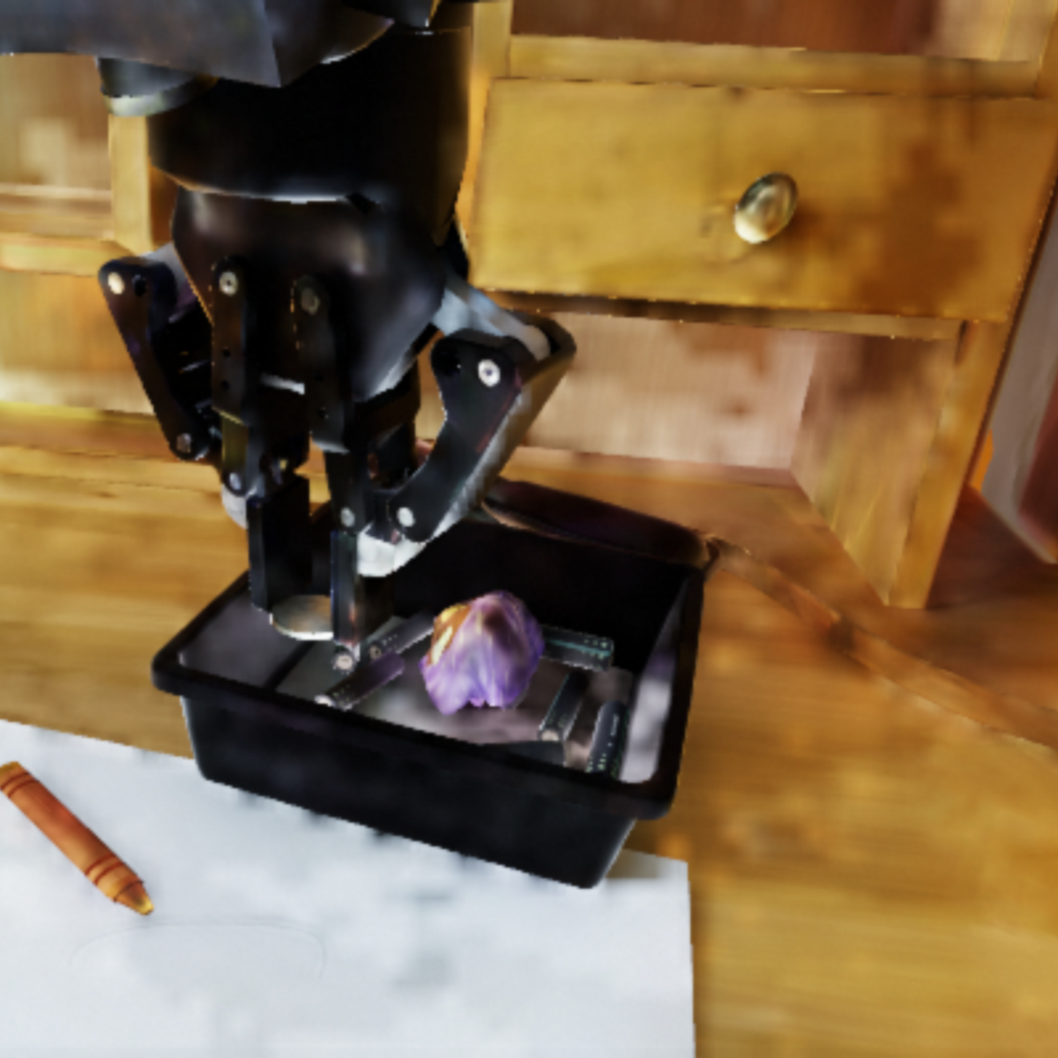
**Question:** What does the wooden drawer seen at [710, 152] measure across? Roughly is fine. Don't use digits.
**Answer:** eight centimetres

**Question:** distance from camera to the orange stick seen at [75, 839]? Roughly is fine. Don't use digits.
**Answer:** thirty-two centimetres

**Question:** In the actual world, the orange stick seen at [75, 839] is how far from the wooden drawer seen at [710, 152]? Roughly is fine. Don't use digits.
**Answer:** thirty-three centimetres

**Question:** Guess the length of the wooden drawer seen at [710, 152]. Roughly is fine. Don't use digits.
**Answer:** twenty-one centimetres

